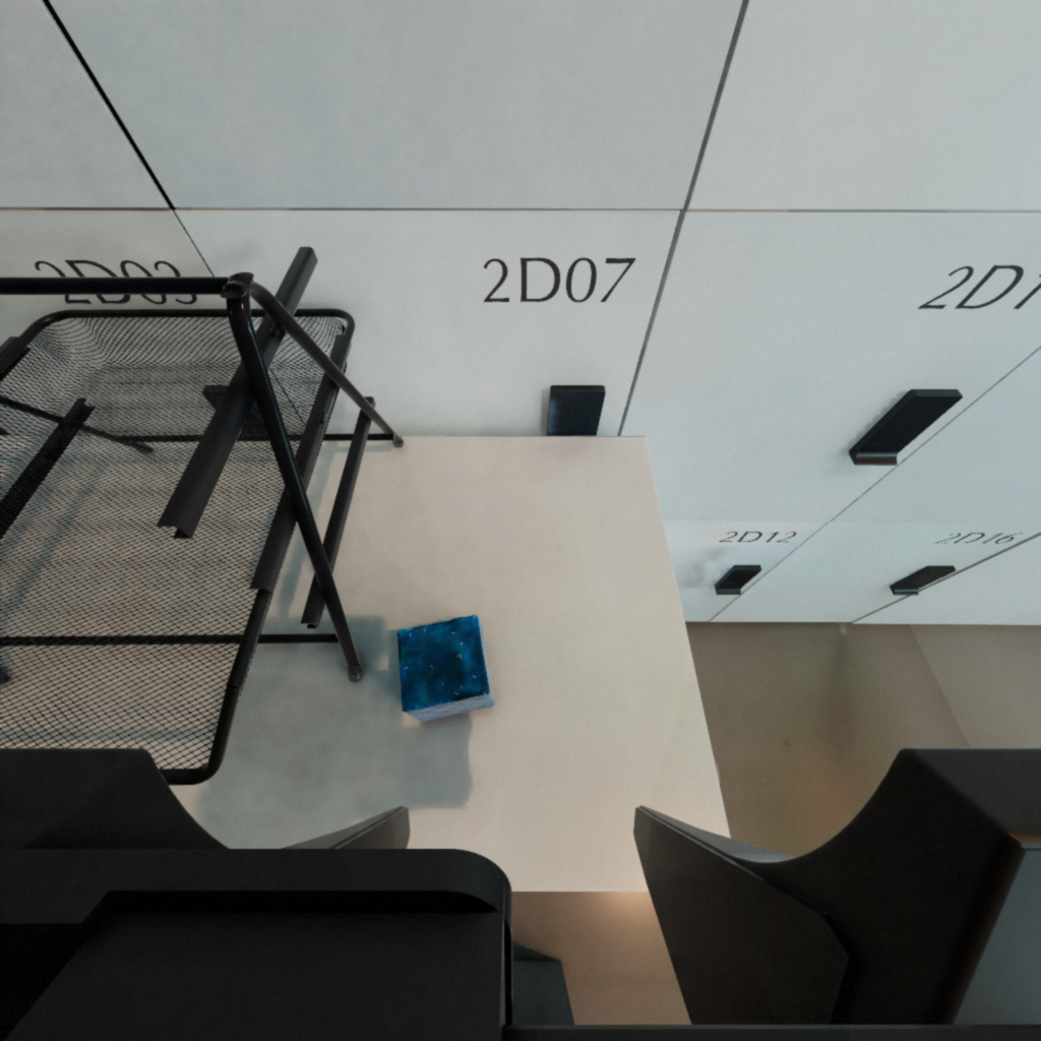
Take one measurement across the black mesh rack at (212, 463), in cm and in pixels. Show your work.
Real span ≈ 25.1 cm
Edge pixels: (201, 276), (201, 782)
Span in the image = 782 - 276 = 506 px
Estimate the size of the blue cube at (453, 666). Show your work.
Real span ≈ 6.0 cm
Edge pixels: (399, 675), (486, 661)
Span in the image = √((486 - 399)² + (675 - 661)²) = 88 px
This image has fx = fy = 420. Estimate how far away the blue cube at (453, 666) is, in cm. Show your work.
Distance = focal length · real span / span in the image = 420 · 6.0 / 88 = 28.6 cm
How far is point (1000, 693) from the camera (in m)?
1.042
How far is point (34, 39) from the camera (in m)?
0.239
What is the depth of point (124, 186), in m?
0.298
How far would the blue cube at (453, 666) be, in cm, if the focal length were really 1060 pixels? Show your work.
Distance = focal length · real span / span in the image = 1060 · 6.0 / 88 = 72.3 cm
